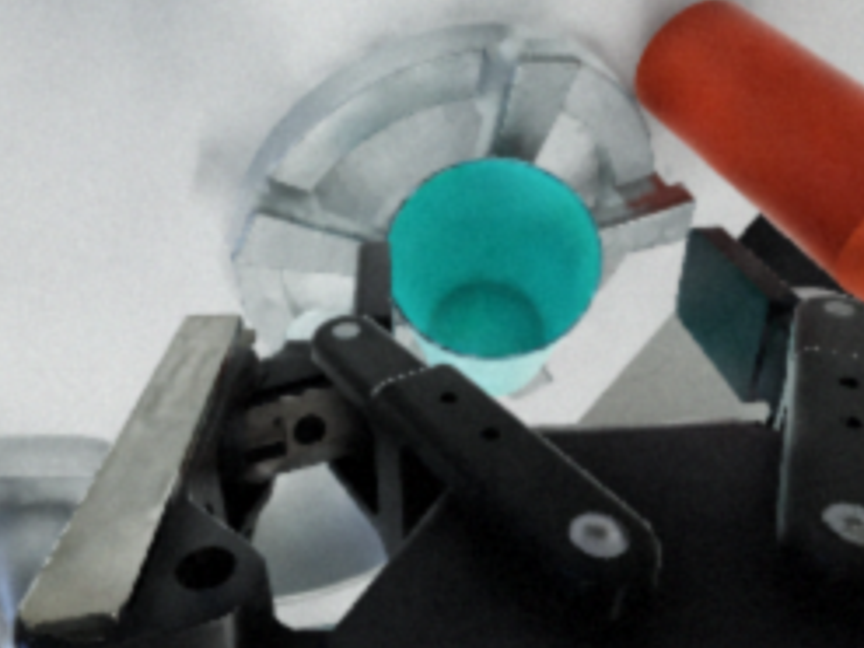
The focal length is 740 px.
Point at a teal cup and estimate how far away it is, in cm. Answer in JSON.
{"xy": [505, 299], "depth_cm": 22.9}
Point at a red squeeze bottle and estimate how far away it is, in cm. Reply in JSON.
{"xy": [774, 113], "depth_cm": 16.7}
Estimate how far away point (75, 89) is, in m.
0.167
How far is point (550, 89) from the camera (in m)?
0.170
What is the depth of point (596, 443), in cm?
9.5
